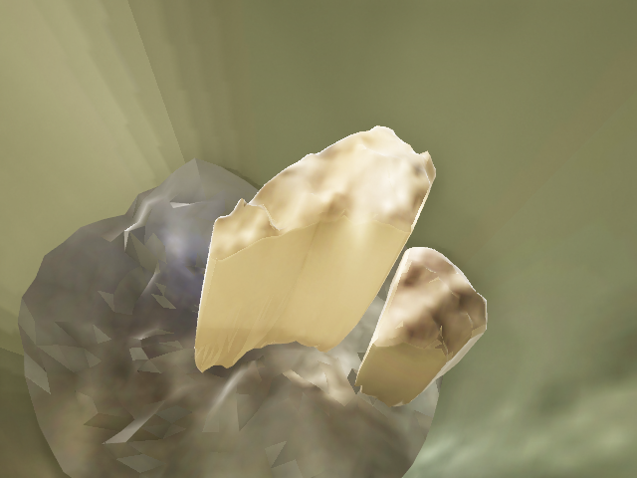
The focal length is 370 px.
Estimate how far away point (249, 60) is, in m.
0.191
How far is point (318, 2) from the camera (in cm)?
16.5
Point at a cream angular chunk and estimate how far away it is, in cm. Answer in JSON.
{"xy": [346, 211], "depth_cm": 13.2}
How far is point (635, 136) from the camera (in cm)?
10.8
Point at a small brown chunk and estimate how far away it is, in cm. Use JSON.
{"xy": [446, 328], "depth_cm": 12.9}
